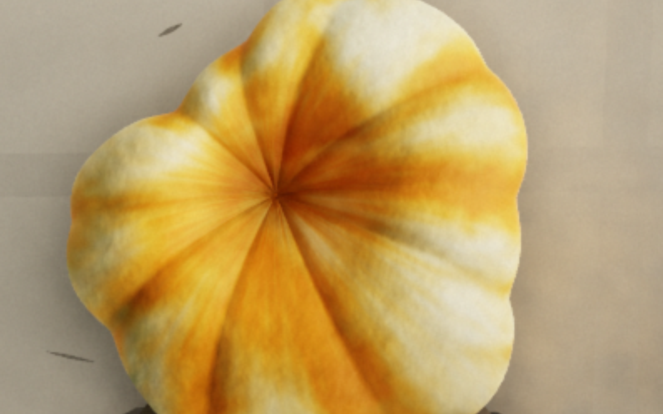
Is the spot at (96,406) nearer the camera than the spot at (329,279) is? No
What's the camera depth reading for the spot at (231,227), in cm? Approximately 11.6 centimeters.
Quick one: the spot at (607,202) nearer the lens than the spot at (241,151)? No
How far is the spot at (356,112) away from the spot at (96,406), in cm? It's about 10.8 centimeters.
